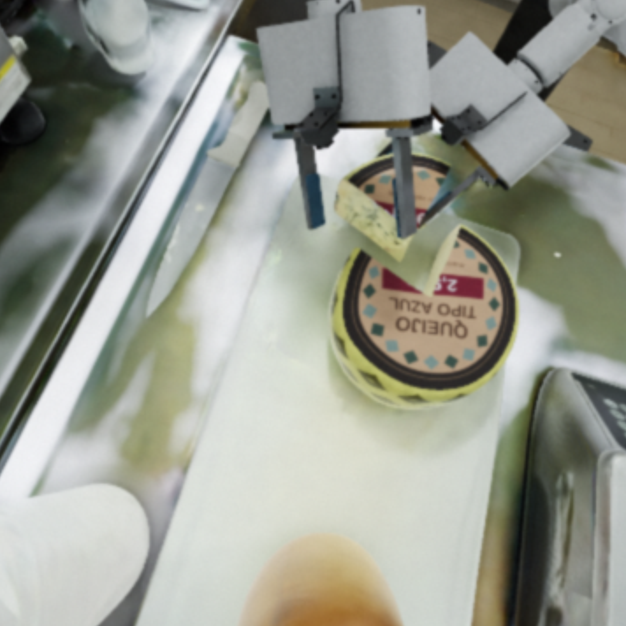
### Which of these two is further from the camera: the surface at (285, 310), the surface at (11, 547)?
surface at (285, 310)

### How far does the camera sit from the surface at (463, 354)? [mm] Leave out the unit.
567

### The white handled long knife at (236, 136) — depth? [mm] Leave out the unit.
703

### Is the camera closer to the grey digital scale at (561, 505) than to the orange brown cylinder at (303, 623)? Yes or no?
No.

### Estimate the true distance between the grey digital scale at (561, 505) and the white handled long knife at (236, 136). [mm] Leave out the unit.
554

